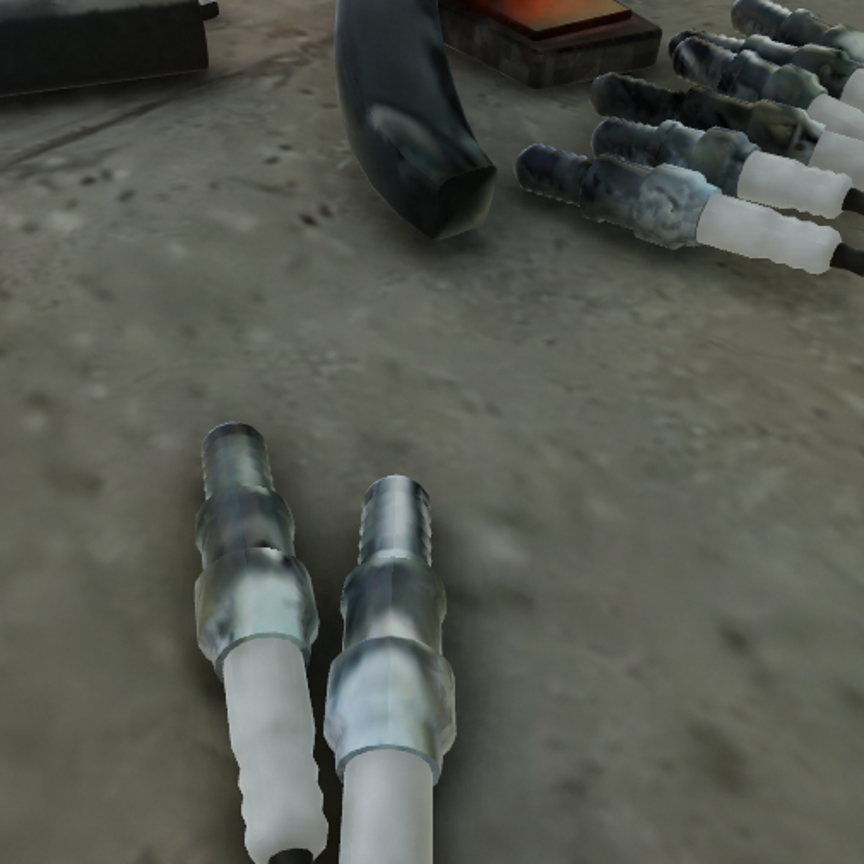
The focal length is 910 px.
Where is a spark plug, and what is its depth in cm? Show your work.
Pixel: (389, 680)
Edges: (323, 730), (454, 730)
Span in the image = 454 − 323 = 131 px
Real span ≈ 1.7 cm
Distance = focal length × real span ÷ span in the image = 910 × 1.7 ÷ 131 = 11.8 cm
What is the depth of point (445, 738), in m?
0.116
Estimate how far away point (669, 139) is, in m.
0.221
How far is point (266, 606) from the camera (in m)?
0.124
